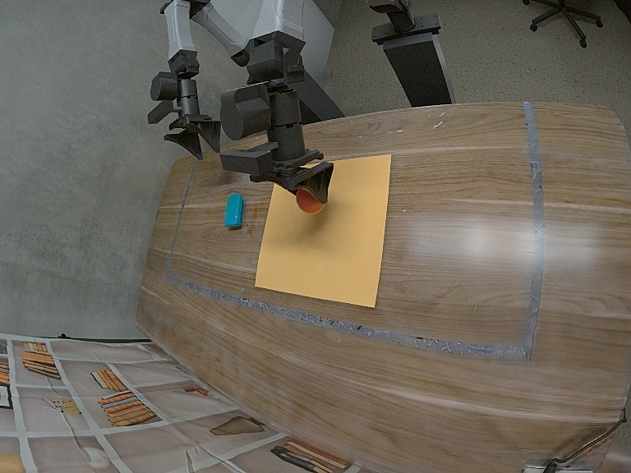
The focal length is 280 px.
The teal rounded case near [235, 200] has a depth from the camera of 0.73 metres.
The actual distance between pixel [607, 152] and the teal rounded case near [235, 200] is close to 0.86 metres.
From where the picture was taken, pixel [217, 133] is about 0.64 metres away.
The depth of pixel [158, 129] is 1.04 metres.
In this photo, of pixel [313, 240] and pixel [370, 374], the one closer to the camera is pixel [370, 374].
The actual distance between pixel [158, 129] and pixel [217, 133] is close to 0.62 metres.
Pixel [392, 98] lies at roughly 1.62 metres from the camera.
The camera's distance to pixel [255, 105] comes out to 0.34 metres.
